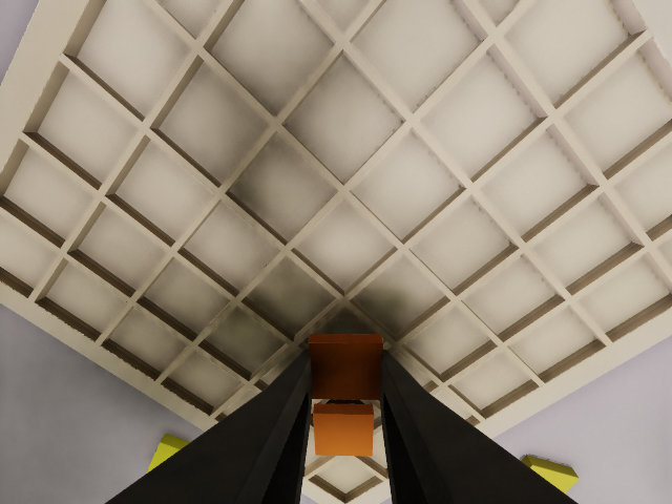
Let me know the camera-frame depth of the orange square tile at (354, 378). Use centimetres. around 10.5 cm
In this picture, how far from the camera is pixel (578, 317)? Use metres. around 0.115 m
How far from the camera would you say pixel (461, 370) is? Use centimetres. around 12.0 cm
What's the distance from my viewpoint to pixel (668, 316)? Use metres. around 0.108 m
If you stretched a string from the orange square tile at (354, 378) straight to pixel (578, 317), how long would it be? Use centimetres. around 9.1 cm
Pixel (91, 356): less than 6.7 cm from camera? no
